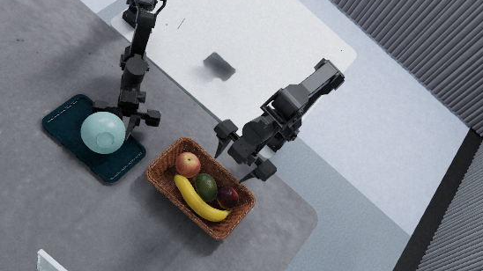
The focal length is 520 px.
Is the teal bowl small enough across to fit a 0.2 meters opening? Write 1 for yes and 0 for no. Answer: 1
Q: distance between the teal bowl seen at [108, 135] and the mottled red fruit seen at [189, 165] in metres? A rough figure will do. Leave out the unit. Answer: 0.2
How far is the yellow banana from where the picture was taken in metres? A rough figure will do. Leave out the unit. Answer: 1.5
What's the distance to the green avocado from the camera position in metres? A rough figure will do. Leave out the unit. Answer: 1.5
